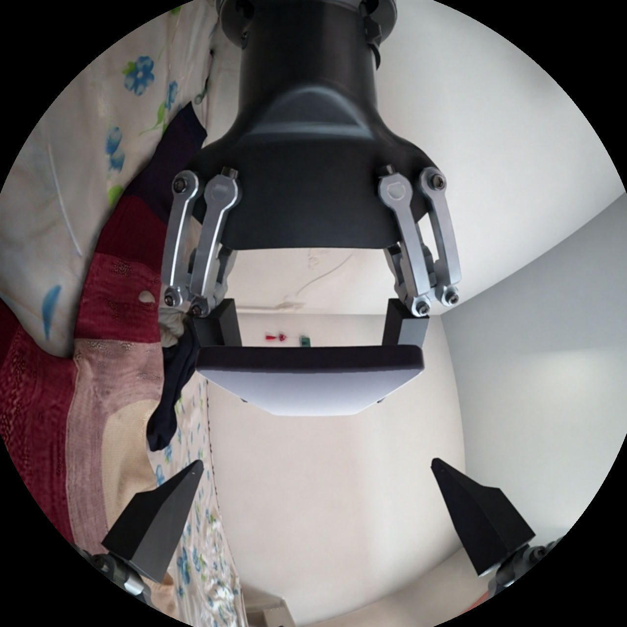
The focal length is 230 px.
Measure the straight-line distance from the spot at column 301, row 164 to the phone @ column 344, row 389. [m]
0.080 m
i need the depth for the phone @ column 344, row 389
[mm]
85 mm
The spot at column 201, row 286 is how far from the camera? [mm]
72 mm
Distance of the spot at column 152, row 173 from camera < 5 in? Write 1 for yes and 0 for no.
0
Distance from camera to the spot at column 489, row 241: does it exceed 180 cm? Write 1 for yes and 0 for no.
0
